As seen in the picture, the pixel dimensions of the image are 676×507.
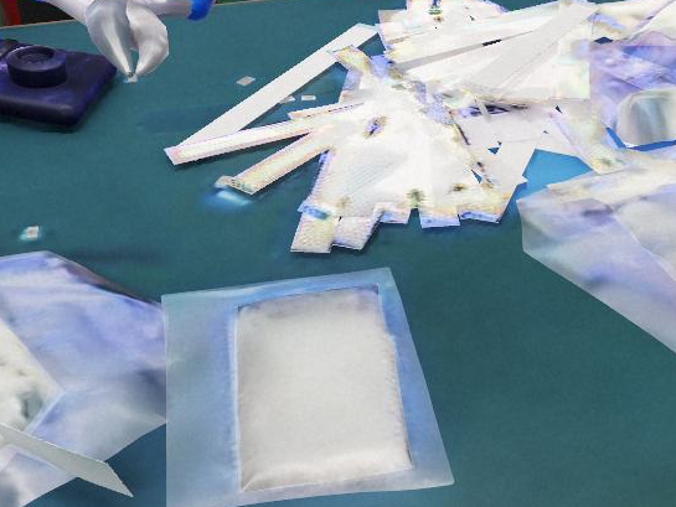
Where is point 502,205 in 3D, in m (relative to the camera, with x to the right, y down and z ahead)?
(0.062, -0.018, 0.437)

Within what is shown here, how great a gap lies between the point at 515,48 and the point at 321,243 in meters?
0.161

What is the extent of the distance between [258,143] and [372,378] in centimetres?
15.9

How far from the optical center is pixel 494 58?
528mm

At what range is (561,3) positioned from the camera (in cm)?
57.3

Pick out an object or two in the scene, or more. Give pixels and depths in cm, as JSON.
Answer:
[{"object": "white packet", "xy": [271, 384], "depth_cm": 35.6}, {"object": "translucent bag", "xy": [658, 268], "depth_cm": 39.6}]

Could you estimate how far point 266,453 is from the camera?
1.091 ft

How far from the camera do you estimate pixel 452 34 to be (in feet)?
1.816

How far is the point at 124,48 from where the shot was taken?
0.241 metres

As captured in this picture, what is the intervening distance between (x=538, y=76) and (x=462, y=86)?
3.6 centimetres

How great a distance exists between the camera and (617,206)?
0.431m

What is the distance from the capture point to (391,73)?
53.3 cm

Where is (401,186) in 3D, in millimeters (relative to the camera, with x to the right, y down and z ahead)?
(24, -26, 449)

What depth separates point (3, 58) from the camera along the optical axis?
0.540m
